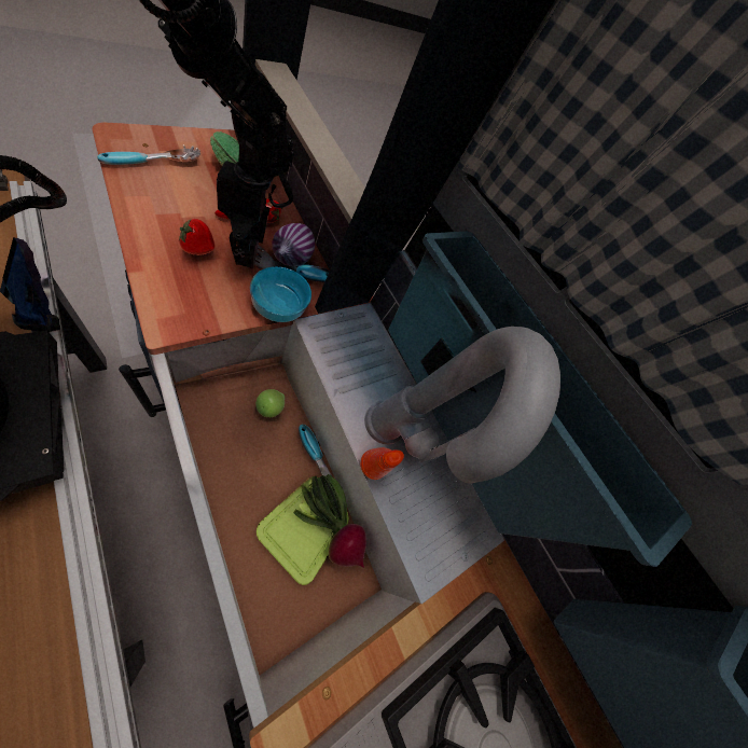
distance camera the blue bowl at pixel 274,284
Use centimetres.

~42.4 centimeters.

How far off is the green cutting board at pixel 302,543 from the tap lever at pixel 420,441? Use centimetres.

~19.2 centimeters.

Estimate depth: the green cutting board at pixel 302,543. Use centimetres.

~37.6 centimeters.

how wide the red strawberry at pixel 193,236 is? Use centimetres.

~3.8 centimeters.

